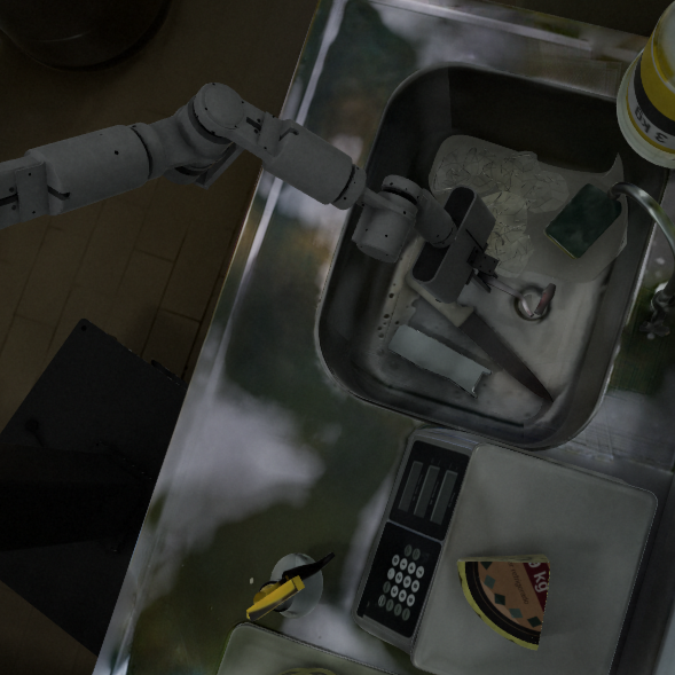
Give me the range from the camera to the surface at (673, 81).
106.1 centimeters
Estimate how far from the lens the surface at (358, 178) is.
112.8 centimeters
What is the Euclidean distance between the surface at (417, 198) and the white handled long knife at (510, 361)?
39.8 centimeters
